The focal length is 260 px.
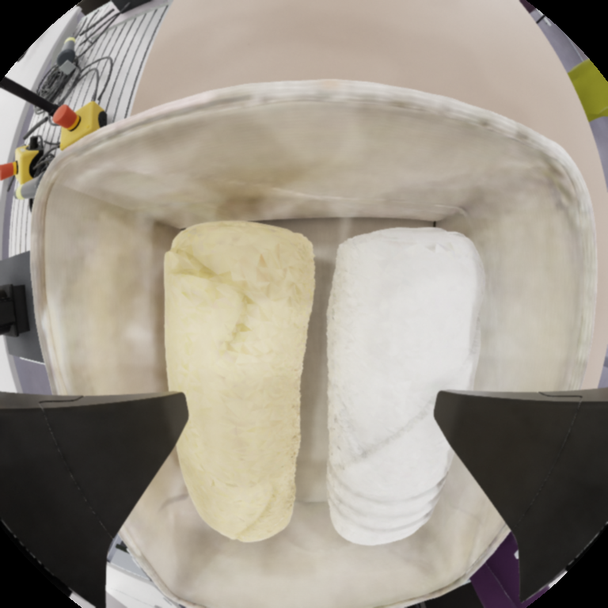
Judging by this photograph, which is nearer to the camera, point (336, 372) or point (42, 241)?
point (42, 241)

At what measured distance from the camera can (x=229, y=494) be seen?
111 mm

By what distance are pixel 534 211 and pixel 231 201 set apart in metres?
0.159

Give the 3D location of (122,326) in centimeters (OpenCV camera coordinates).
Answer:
(-10.9, 1.3, 12.8)

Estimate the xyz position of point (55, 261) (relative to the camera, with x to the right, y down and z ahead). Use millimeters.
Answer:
(-103, -17, 71)

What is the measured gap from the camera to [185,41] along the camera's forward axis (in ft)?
0.493

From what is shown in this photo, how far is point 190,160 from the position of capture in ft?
0.271

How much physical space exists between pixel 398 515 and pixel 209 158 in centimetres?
20.9

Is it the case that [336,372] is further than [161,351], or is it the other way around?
[161,351]

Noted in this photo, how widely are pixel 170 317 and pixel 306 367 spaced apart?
106 mm

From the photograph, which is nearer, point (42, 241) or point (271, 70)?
point (42, 241)

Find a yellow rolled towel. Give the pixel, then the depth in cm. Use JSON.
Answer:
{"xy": [246, 321], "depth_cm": 10.3}

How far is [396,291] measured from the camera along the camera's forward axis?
10.2 centimetres

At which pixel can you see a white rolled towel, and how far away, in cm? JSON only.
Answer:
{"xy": [395, 302], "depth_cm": 10.3}

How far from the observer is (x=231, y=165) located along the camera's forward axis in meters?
0.093

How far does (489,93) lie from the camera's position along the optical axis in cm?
15.6

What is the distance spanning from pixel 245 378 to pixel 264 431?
3.4 cm

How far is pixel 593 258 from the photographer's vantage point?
0.174ft

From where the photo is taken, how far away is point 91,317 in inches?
3.79
